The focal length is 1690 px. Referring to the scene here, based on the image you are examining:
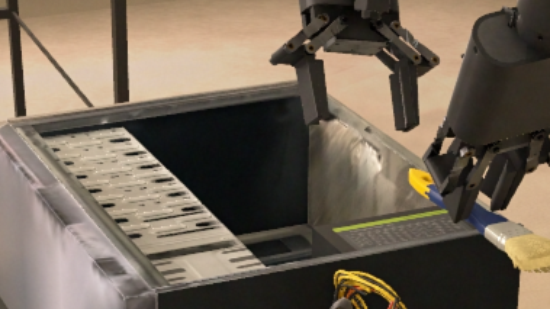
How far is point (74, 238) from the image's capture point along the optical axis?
4.509ft

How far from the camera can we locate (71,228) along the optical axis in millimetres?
1389

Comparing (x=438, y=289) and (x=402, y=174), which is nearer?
(x=438, y=289)

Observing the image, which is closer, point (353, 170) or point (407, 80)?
point (407, 80)

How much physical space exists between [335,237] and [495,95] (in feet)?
1.117

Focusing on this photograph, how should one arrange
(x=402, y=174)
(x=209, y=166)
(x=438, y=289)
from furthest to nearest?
1. (x=209, y=166)
2. (x=402, y=174)
3. (x=438, y=289)

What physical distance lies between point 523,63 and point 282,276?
12.80 inches

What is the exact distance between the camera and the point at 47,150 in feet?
5.121

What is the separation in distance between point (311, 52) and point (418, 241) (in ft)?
0.687

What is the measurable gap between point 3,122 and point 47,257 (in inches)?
8.23

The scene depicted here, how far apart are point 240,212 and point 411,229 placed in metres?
0.382

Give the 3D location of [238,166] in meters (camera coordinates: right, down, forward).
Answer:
(-0.038, 0.012, 1.755)

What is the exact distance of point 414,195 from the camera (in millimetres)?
1575

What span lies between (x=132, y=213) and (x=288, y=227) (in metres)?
0.380

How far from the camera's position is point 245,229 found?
178.6cm

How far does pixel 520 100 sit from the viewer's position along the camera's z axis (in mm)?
1117

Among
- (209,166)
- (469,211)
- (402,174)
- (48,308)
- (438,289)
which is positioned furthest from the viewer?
(209,166)

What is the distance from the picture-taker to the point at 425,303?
1.388m

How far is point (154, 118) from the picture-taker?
5.566 feet

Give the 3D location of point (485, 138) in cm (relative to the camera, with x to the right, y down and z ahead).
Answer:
(14.2, -1.1, 114.5)

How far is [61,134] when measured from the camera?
5.447 feet

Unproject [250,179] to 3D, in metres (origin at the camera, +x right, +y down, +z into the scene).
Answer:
(-0.026, 0.026, 1.767)

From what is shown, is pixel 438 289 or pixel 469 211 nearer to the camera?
pixel 469 211
